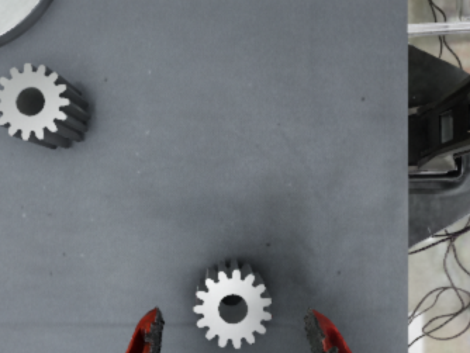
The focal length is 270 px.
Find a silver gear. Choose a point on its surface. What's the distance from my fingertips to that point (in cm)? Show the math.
Where the fingertips would meet: at (233, 319), depth ≈ 12.3 cm
Silver gear: at (244, 315), depth ≈ 14.5 cm
Forward = object depth - fingertip depth = 14.5 - 12.3 = 2.2 cm
Right of the fingertips ≈ 0.7 cm
Down from the fingertips ≈ 0.8 cm
Total distance = √(forward² + right² + down²) = √(2.2² + 0.7² + 0.8²) = 2.4 cm
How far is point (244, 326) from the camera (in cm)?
14.3
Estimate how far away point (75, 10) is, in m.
0.17
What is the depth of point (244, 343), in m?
0.17
